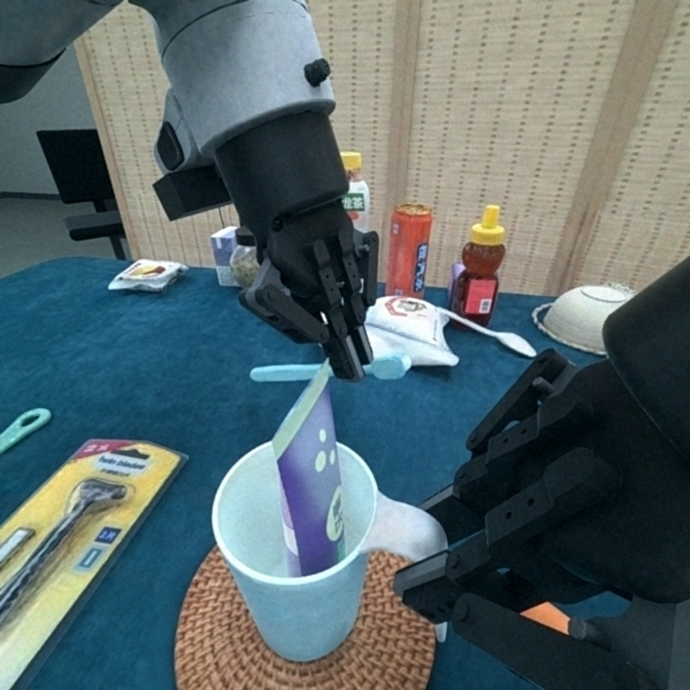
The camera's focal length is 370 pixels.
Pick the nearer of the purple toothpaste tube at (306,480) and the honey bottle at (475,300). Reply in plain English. Between the purple toothpaste tube at (306,480) and the honey bottle at (475,300), the one that comes first in depth is the purple toothpaste tube.
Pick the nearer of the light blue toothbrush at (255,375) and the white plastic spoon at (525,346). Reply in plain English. Between the light blue toothbrush at (255,375) and the white plastic spoon at (525,346), the one that comes first in depth is the light blue toothbrush.
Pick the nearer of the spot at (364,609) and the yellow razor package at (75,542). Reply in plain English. Between the spot at (364,609) and the yellow razor package at (75,542), the one that comes first in depth is the spot at (364,609).
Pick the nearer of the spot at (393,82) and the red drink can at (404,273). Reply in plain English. Between the spot at (393,82) and the red drink can at (404,273), the one that comes first in depth is the red drink can at (404,273).
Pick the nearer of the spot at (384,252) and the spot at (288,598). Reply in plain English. Between the spot at (384,252) and the spot at (288,598), the one that comes first in depth is the spot at (288,598).
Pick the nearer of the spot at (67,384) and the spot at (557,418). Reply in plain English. Between the spot at (67,384) and the spot at (557,418), the one that comes first in depth is the spot at (557,418).
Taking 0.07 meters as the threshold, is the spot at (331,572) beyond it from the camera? yes
